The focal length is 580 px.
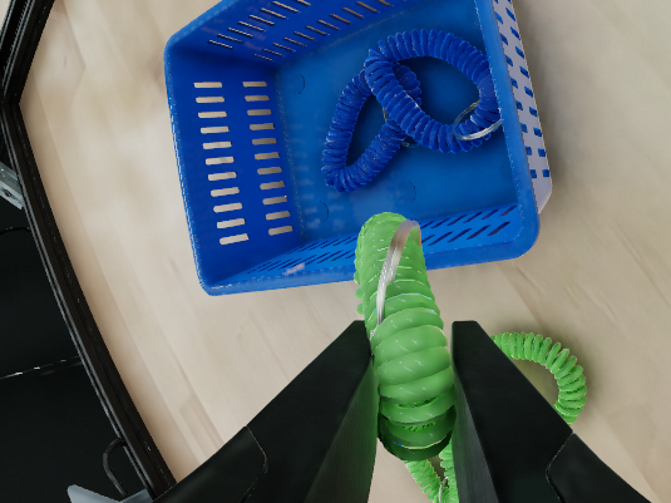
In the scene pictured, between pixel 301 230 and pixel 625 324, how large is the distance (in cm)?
15.3

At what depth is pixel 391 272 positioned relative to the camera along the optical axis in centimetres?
7.7

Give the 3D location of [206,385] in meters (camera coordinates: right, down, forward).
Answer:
(-0.086, 0.088, 0.368)

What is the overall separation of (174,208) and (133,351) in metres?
0.139

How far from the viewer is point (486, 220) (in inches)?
7.49

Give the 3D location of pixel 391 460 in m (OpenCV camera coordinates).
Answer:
(0.026, 0.104, 0.272)

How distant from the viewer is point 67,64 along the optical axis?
44.9cm

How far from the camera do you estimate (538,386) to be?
0.214 meters

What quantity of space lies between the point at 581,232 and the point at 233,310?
20.7 centimetres

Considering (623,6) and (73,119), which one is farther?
(73,119)

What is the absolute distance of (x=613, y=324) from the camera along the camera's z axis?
0.190 meters

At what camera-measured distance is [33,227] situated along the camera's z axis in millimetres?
496

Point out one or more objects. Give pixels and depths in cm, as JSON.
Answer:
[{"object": "blue ring", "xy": [480, 70], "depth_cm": 19.5}, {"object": "green ring", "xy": [384, 269], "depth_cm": 7.7}, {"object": "blue bin", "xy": [507, 168], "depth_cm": 20.3}]

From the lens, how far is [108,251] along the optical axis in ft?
1.415

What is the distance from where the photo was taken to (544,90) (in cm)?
19.3

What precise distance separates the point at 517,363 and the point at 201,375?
22.4 centimetres

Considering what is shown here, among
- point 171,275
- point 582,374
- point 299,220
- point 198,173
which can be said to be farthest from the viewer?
point 171,275

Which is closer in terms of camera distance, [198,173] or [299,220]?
[198,173]
